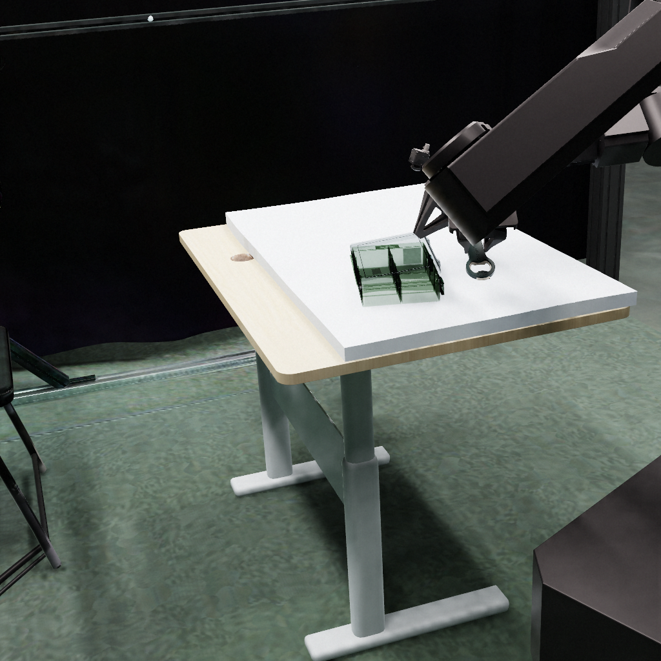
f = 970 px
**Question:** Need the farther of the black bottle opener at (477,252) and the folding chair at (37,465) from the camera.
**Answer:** the folding chair

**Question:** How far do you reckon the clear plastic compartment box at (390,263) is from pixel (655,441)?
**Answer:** 1.10 metres

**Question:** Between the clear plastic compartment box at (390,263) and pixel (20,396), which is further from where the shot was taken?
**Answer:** pixel (20,396)

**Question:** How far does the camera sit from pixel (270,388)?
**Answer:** 2.15 metres

